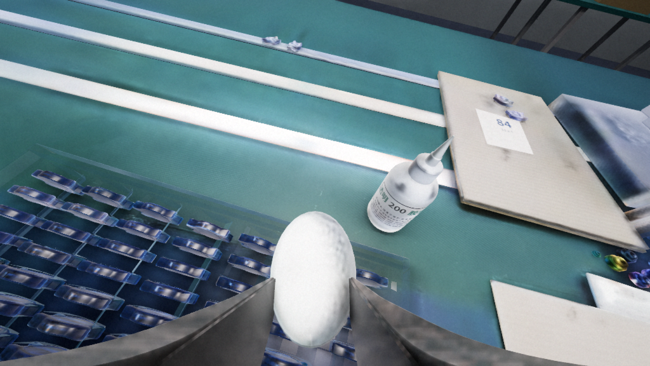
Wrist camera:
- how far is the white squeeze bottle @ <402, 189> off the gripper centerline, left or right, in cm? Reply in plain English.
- Around 8.4 centimeters to the right.
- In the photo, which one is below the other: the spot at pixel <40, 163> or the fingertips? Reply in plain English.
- The fingertips appear below the spot at pixel <40, 163> in the photo.
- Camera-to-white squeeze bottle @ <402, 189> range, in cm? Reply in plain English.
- The white squeeze bottle @ <402, 189> sits about 20.5 centimeters away.
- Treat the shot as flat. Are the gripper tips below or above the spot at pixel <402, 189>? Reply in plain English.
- In the shot, the gripper tips are below the spot at pixel <402, 189>.
